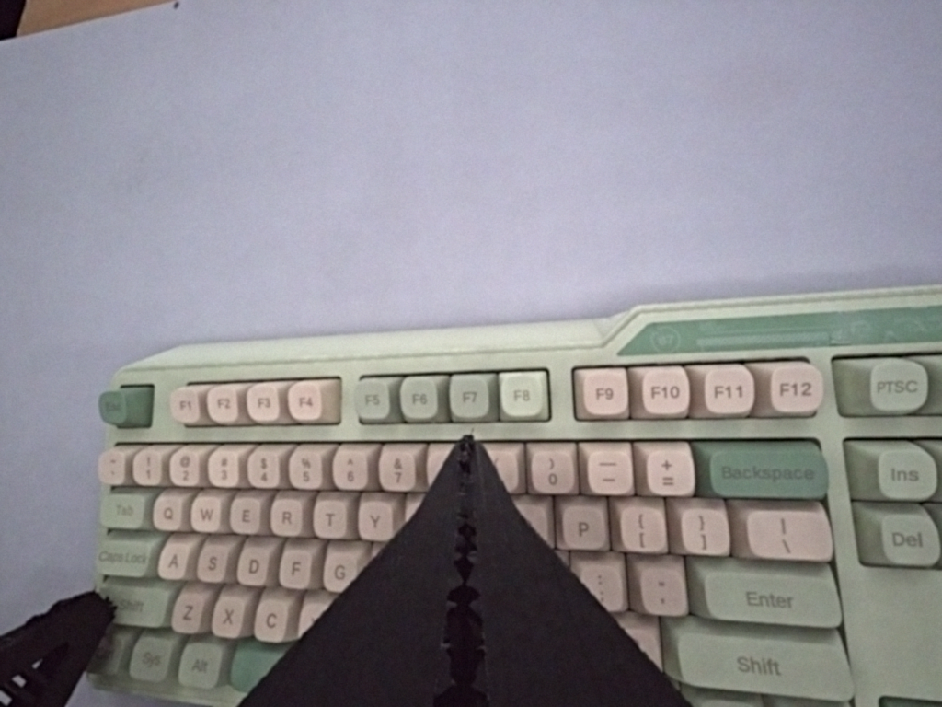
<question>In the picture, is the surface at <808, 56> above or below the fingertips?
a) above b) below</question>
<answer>a)</answer>
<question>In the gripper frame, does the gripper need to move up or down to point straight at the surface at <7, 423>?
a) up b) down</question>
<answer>b)</answer>
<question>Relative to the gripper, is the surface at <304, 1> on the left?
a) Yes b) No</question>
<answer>a)</answer>
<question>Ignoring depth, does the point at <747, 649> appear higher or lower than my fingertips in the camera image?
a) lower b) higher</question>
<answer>a)</answer>
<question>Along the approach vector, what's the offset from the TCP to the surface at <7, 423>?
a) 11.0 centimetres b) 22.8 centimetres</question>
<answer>a)</answer>
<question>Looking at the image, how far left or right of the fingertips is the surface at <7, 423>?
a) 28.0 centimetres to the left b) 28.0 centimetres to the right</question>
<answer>a)</answer>
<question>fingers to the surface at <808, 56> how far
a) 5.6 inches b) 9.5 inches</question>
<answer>b)</answer>
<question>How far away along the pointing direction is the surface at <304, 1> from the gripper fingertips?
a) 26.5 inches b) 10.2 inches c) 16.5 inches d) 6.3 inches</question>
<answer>b)</answer>
